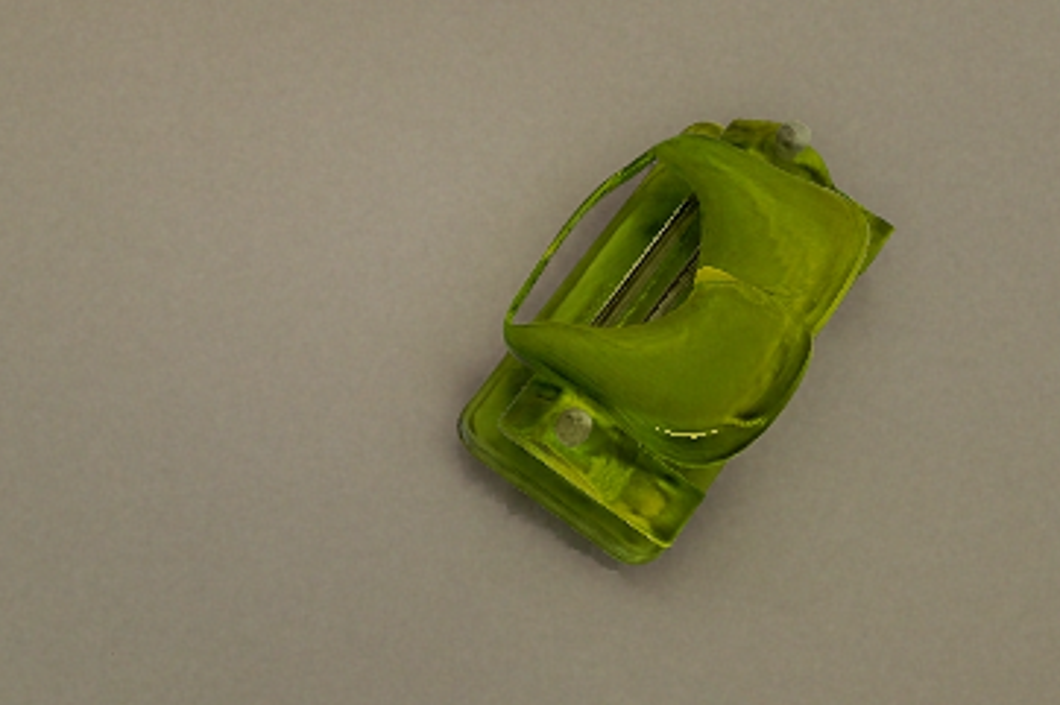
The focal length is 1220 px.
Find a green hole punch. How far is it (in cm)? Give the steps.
Location: (598, 449)
Edge pixels: (538, 502), (808, 132)
Apparent size = sqrt((808 - 538)**2 + (502 - 132)**2) = 458 px
Physical size ~ 9.8 cm
Depth = focal length * physical size / apparent size = 1220 * 9.8 / 458 = 26.1 cm
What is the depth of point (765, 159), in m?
0.265
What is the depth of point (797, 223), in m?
0.248
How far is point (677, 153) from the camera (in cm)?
26.3
